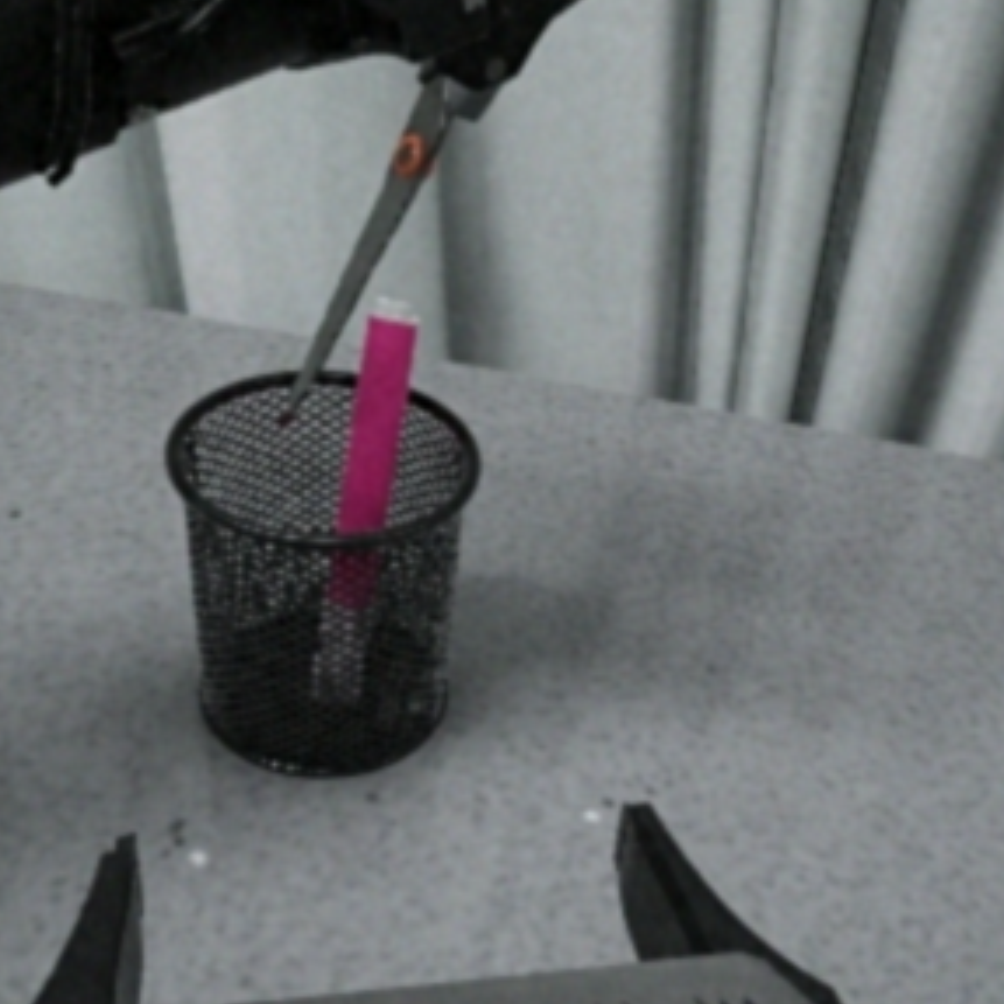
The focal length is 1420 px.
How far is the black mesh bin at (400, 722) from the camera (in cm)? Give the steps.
Actual span ≈ 7.9 cm
Opposite edges: (193, 575), (458, 575)
Span in the image = 458 − 193 = 265 px
Depth = focal length × actual span ÷ span in the image = 1420 × 7.9 ÷ 265 = 42.3 cm
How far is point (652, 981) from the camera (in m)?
0.183
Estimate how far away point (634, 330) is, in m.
0.690
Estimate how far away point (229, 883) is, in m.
0.423
